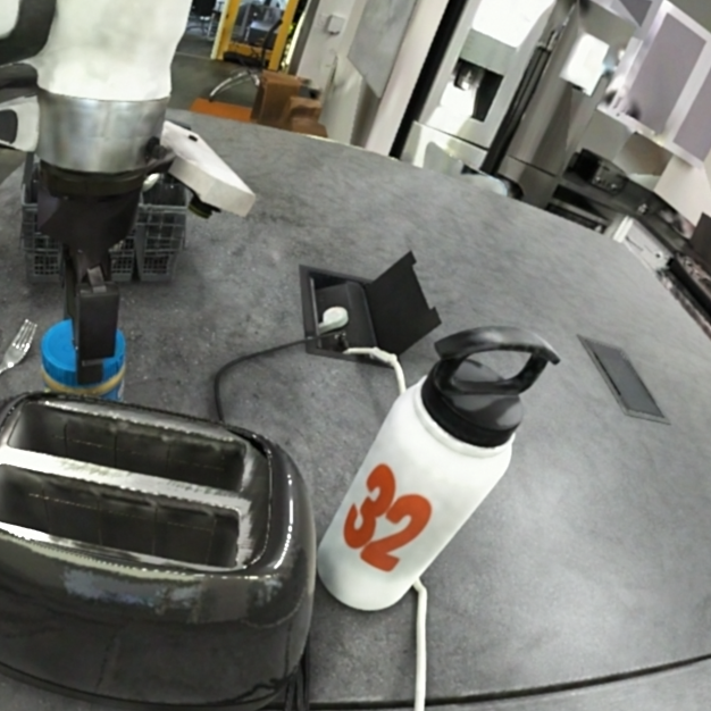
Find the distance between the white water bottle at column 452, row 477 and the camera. 337 millimetres
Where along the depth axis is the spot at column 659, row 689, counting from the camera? 464 millimetres
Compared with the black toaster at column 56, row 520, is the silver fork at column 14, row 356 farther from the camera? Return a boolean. true
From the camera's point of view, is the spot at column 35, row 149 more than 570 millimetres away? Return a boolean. false
